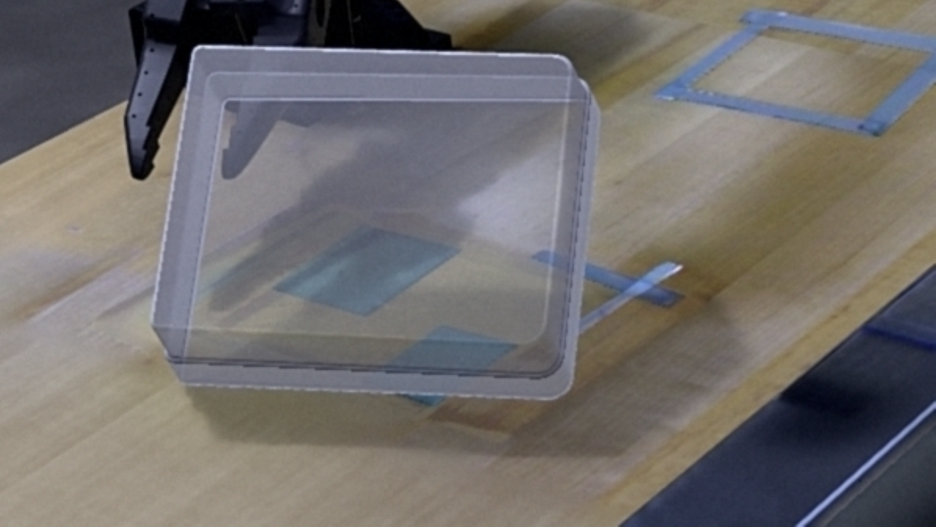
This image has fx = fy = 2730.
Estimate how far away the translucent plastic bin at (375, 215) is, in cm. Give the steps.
Actual span ≈ 15.2 cm
Edges: (168, 211), (589, 228)
Apparent span = √((589 - 168)² + (228 - 211)²) = 421 px
Depth = focal length · actual span / apparent span = 2730 · 15.2 / 421 = 98.6 cm
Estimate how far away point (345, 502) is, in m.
0.937
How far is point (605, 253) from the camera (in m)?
1.079
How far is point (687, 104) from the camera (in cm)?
119.5
